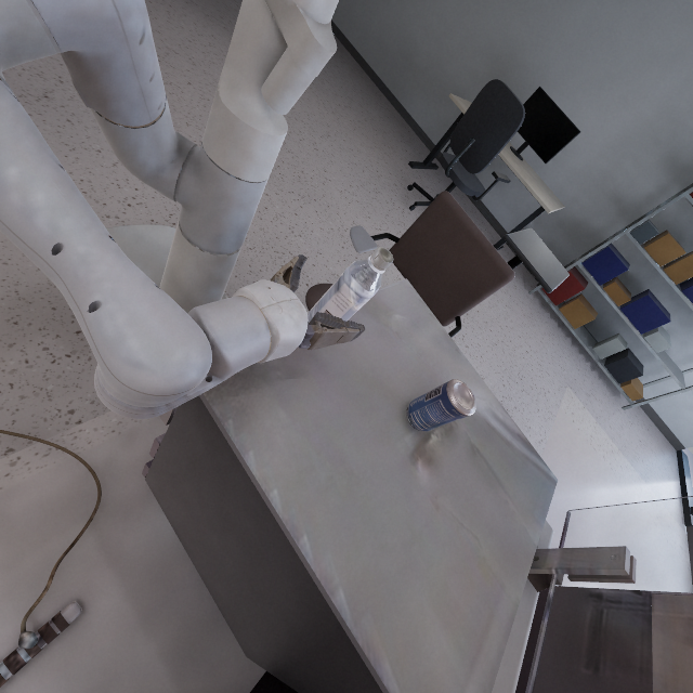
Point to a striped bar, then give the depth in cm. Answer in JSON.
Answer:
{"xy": [24, 654], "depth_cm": 77.2}

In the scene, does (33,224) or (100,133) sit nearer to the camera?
(33,224)

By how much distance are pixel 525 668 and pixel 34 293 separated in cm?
197.8

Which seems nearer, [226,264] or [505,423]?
[505,423]

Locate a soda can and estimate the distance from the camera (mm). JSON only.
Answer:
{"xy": [457, 400], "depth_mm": 548}

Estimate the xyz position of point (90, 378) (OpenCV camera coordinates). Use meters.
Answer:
(-0.886, 0.110, 1.134)

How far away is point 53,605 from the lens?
2.799ft

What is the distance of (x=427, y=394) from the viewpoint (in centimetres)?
59.8

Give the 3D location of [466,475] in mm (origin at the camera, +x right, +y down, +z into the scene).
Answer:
(234, 253, 642)

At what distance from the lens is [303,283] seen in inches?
75.27

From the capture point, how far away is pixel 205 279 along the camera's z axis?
87.1 centimetres

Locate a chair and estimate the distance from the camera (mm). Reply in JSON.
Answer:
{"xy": [441, 247], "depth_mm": 1280}

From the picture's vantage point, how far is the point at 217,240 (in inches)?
30.34

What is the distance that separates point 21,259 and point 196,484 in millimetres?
1203

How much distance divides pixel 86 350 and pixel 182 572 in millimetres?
818

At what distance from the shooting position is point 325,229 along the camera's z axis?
2281 mm

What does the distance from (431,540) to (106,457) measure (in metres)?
1.050

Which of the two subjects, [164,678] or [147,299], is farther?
[164,678]

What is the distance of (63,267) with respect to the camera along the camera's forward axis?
24.9 cm

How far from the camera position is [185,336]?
266mm
